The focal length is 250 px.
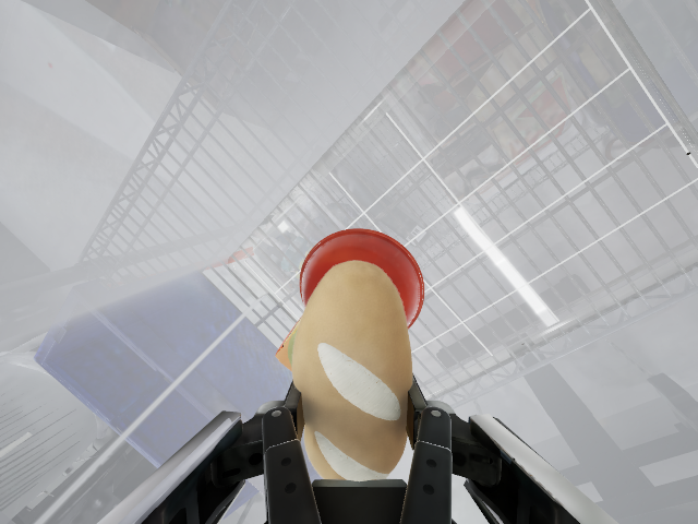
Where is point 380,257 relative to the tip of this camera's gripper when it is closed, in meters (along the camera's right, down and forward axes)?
(0.030, -0.079, 0.113)

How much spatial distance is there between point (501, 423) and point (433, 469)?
43 millimetres

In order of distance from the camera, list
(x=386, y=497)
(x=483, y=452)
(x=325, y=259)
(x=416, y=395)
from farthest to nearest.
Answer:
(x=325, y=259)
(x=416, y=395)
(x=483, y=452)
(x=386, y=497)

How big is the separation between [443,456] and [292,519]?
0.157 ft

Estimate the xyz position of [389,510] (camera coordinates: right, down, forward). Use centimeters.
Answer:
(1.2, 7.0, 7.2)

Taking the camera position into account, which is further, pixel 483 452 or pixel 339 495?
pixel 483 452

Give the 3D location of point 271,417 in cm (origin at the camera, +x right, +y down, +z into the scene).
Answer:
(-3.2, 6.4, 10.5)

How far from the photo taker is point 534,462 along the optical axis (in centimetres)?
8.3

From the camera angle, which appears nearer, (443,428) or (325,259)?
(443,428)

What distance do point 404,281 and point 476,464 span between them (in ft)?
0.600

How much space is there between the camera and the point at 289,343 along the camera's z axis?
0.202m

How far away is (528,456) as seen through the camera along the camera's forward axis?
0.085m

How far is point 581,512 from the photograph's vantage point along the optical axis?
0.221 feet

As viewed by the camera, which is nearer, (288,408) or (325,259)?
(288,408)

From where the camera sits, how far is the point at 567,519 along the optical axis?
0.218 ft

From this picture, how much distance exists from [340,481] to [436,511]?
30 mm

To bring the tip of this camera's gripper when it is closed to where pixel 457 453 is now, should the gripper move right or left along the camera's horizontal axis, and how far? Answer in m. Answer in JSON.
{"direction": "right", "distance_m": 0.040}

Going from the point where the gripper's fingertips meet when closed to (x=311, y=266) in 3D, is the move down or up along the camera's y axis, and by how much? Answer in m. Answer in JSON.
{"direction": "up", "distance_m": 0.068}

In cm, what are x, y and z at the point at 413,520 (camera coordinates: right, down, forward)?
(1.6, 6.4, 6.3)

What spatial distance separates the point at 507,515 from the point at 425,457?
0.134ft

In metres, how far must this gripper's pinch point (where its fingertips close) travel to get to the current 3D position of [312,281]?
0.143

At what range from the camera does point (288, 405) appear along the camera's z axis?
11.6 centimetres

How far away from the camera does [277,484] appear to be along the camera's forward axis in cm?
7.2

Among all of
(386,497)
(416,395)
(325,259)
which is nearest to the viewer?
(386,497)

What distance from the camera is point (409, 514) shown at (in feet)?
0.210

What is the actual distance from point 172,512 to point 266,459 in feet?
0.091

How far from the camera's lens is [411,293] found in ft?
0.913
